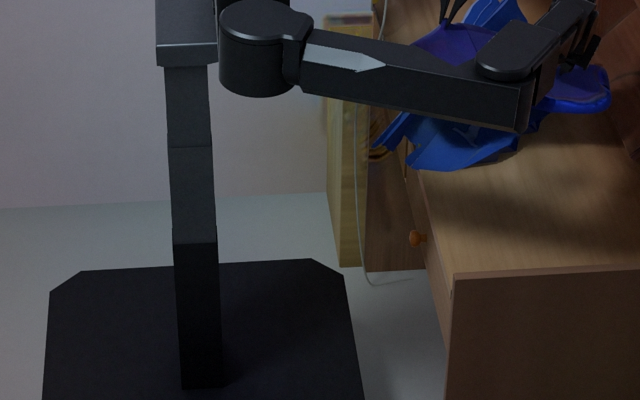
For the point at <475, 143> and the point at <88, 274>, which is farther from the camera?
a: the point at <475, 143>
b: the point at <88, 274>
=> b
How far is the point at <284, 395> from me, looking through this camera?
a: 32 ft
b: 5 ft
c: 9 ft
d: 17 ft
=> c
The point at <439, 307>: less than 20 ft from camera?
a: Yes
b: No
=> a
